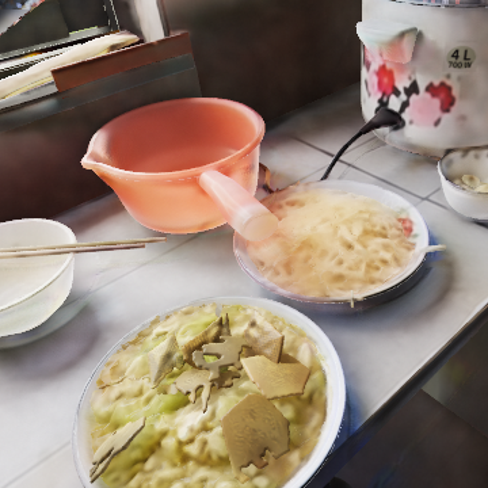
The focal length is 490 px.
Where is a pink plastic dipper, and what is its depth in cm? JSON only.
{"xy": [167, 163], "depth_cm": 62.1}
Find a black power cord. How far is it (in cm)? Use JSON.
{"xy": [384, 118], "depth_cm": 59.2}
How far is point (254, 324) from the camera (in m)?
0.365
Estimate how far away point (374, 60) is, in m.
0.589
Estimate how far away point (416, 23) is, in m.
0.520
